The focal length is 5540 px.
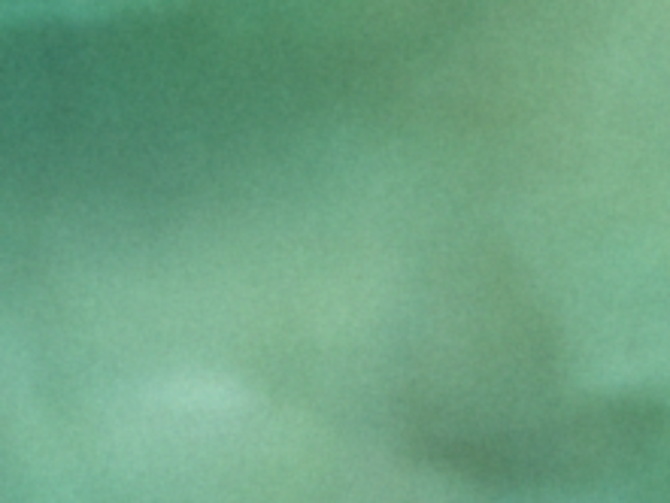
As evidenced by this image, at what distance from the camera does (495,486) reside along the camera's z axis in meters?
0.660

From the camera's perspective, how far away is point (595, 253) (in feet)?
2.184

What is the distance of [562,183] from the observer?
26.37 inches

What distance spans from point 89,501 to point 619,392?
0.064 m

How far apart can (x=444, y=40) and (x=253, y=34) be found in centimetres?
2.4

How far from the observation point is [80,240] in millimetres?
660

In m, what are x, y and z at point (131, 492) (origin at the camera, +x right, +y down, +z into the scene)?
(-0.024, 0.029, 0.658)

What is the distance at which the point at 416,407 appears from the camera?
2.180 ft

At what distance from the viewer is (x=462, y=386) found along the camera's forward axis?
66.4cm

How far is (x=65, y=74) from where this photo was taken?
664 millimetres

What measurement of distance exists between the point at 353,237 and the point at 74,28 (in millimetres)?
42

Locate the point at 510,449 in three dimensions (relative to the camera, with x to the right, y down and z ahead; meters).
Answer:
(0.021, 0.024, 0.661)

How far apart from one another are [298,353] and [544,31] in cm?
5.1

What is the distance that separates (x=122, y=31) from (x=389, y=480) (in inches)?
2.48

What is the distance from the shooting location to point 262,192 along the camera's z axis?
66.8 centimetres

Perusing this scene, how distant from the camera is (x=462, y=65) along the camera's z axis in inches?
26.63

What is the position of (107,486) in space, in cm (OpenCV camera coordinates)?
(-2.7, 2.8, 65.7)
